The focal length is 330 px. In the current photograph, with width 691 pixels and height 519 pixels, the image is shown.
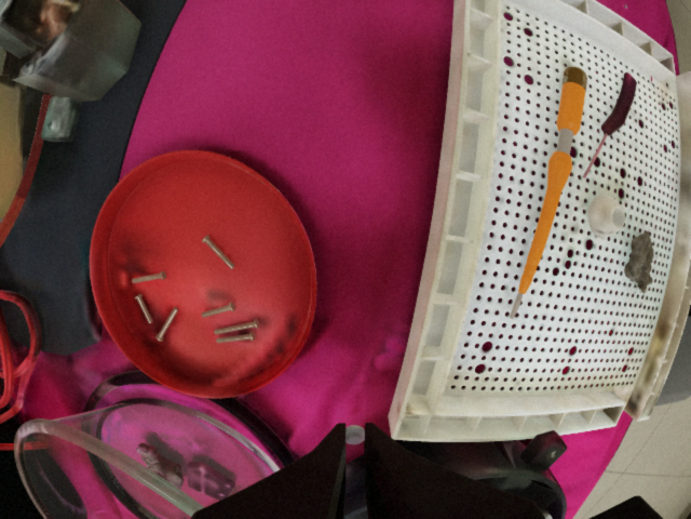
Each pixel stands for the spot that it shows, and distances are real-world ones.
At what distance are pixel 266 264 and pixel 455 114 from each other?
0.095 meters

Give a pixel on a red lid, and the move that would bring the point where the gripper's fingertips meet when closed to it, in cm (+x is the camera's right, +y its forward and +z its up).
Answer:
(253,223), offset (-4.1, 2.4, 7.7)

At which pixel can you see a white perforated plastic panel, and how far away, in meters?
[484, 98], 0.116 meters

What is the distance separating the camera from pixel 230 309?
12.8 centimetres

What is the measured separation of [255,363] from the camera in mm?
137

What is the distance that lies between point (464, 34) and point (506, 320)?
124mm

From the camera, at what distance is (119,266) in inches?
5.10

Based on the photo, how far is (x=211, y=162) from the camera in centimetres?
12.3

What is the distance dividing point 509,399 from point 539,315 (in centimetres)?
4.5

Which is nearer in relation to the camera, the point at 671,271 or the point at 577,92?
the point at 577,92

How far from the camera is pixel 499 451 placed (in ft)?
0.412

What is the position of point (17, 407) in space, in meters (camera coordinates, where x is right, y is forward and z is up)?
(-0.246, 0.137, -0.111)

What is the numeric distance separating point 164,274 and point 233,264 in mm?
34

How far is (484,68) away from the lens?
0.367 feet

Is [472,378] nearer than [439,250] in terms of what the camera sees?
No

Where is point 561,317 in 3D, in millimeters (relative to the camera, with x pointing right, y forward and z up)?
(107, 135, -29)

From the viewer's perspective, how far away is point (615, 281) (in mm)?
132

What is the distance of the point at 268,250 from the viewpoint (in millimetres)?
129
